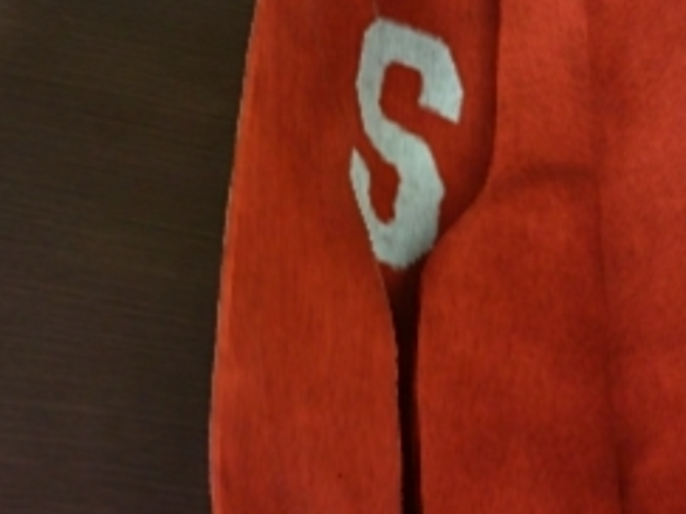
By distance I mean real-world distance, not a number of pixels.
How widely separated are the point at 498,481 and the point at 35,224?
10.1 cm

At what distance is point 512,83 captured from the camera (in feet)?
0.725

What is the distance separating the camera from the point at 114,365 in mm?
209

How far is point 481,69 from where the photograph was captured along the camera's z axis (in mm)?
223

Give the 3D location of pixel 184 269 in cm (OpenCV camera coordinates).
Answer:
(-3.1, 0.2, 22.1)

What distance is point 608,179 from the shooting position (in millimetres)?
224

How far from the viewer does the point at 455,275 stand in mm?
186

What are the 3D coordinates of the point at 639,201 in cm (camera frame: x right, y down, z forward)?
(5.6, -1.0, 21.9)

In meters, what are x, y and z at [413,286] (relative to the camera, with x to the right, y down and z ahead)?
(0.012, 0.005, 0.188)

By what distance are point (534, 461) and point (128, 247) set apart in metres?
0.088

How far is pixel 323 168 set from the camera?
0.166 meters

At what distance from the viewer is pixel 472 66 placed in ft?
0.726

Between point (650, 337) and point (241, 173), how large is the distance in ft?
0.309

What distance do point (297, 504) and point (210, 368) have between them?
0.091 meters

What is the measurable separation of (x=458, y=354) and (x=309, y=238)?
4.0cm

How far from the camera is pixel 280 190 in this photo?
14.9 centimetres

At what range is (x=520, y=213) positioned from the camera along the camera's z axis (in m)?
0.202

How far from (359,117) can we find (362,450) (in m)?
0.064
